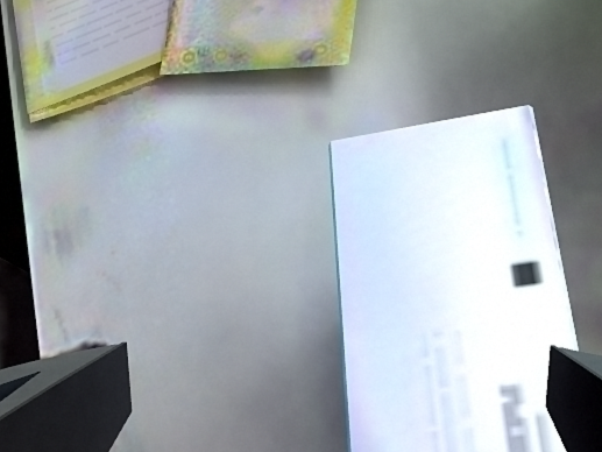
Taking depth into account, the surface at (x=368, y=196) and the surface at (x=260, y=53) are 0.142 metres apart.
Taking depth into account, the surface at (x=247, y=30) and the surface at (x=420, y=184) are 0.156 metres apart.
Taking depth into account, the surface at (x=368, y=273) and the surface at (x=87, y=79) are 0.198 metres apart.
Of the surface at (x=87, y=79) and the surface at (x=369, y=380), the one in front from the camera's view is the surface at (x=369, y=380).
The range from the camera to the surface at (x=420, y=184) is 0.170 metres.
The surface at (x=368, y=273) is at a depth of 0.166 metres.
In this image, the depth of the surface at (x=247, y=30) is roughly 0.304 metres.
Of the pair the surface at (x=260, y=53) and the surface at (x=368, y=196), the one farther out is the surface at (x=260, y=53).
